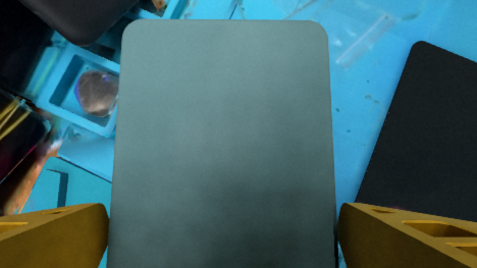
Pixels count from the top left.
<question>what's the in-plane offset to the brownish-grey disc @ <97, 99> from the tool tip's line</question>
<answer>You'd go 8.7 centimetres to the left and 2.7 centimetres up.</answer>
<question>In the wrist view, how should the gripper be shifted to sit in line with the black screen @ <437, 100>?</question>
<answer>Correction is 13.8 centimetres to the right and 2.5 centimetres up.</answer>
